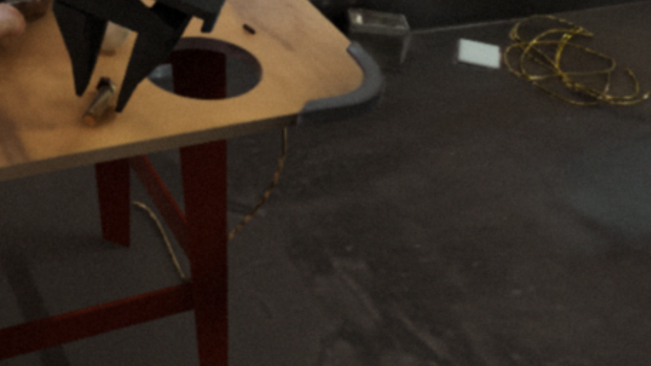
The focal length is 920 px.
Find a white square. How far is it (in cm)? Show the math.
Position in the image: (470, 56)
Edge pixels: (455, 50), (498, 58)
Size in pixels = sqrt((498 - 455)**2 + (58 - 50)**2) = 44 px
True size ~ 8.1 cm
Depth = focal length * true size / size in pixels = 920 * 8.1 / 44 = 169.4 cm
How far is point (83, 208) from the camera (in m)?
1.286
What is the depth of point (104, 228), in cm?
122.4
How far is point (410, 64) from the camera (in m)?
1.700
